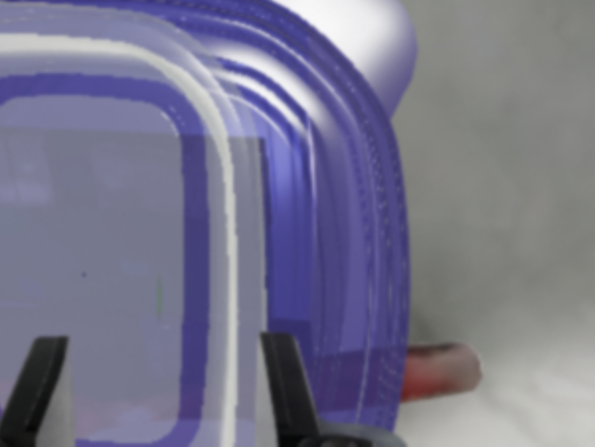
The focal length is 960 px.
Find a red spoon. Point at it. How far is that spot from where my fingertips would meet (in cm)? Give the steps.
Where the fingertips would meet: at (164, 386), depth ≈ 16.6 cm
Red spoon: at (441, 374), depth ≈ 26.1 cm
Forward = object depth - fingertip depth = 26.1 - 16.6 = 9.5 cm
Right of the fingertips ≈ 7.2 cm
Down from the fingertips ≈ 1.9 cm
Total distance = √(forward² + right² + down²) = √(9.5² + 7.2² + 1.9²) = 12.1 cm
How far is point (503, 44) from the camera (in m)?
0.31
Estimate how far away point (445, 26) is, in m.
0.31
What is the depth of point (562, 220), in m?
0.31
